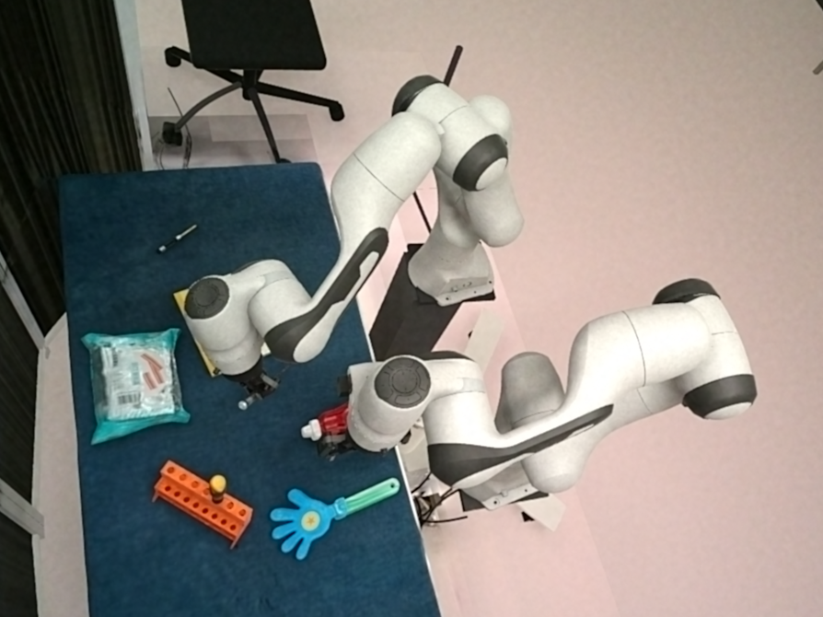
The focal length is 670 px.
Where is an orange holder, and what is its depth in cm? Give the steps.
Pixel: (185, 499)
Opposite edges: (160, 479), (243, 530)
Size in the image = sqrt((243 - 160)**2 + (530 - 479)**2) = 97 px
Physical size ~ 17.9 cm
Distance from the camera = focal length * physical size / size in the image = 670 * 17.9 / 97 = 123.6 cm
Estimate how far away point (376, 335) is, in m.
2.027
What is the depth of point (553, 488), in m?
1.145
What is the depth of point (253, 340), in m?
1.093
